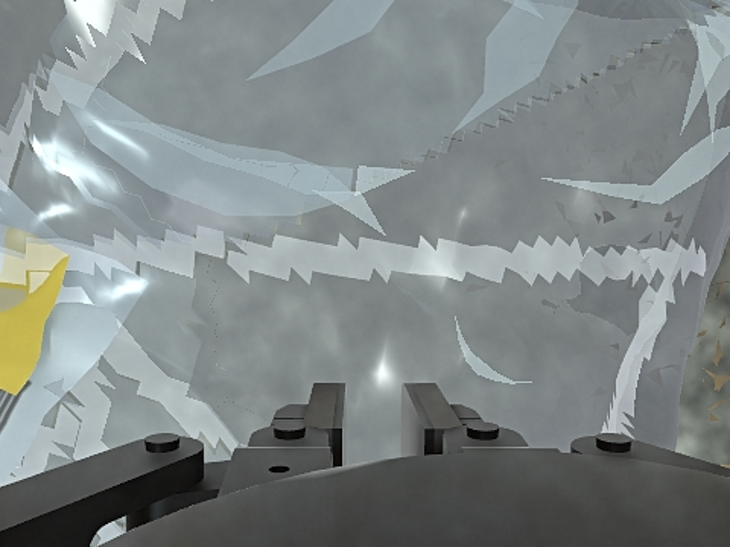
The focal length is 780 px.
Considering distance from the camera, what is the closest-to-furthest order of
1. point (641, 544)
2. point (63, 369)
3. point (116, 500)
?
1. point (641, 544)
2. point (116, 500)
3. point (63, 369)

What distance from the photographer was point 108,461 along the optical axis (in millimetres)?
107

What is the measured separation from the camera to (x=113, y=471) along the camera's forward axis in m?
0.103

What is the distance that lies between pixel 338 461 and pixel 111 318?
0.275 feet

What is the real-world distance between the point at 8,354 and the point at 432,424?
10.8 cm

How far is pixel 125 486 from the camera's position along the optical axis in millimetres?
99

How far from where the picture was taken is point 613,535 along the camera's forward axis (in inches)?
0.92

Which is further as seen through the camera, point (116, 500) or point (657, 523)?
point (116, 500)

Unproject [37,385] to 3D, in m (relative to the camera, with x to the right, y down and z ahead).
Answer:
(-0.080, 0.027, 0.188)

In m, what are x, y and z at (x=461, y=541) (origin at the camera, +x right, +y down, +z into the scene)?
(0.003, 0.008, 0.023)

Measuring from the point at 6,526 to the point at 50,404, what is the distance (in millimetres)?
110

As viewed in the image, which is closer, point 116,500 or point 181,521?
point 181,521

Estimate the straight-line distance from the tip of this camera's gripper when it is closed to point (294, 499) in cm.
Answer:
13.2

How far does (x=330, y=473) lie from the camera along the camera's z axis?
31 millimetres

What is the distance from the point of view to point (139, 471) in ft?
0.337

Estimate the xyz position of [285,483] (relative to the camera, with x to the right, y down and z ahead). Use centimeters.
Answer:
(-0.3, 0.8, 3.0)

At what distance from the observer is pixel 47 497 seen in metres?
0.093

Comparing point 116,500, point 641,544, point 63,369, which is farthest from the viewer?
point 63,369

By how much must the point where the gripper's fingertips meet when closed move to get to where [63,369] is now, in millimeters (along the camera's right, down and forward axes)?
(-75, -10, 29)

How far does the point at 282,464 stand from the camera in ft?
0.299

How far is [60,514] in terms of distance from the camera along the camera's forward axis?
90 millimetres

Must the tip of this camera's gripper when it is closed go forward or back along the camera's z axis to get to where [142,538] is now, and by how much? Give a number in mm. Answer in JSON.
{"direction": "back", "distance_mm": 128}

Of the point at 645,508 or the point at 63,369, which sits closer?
the point at 645,508
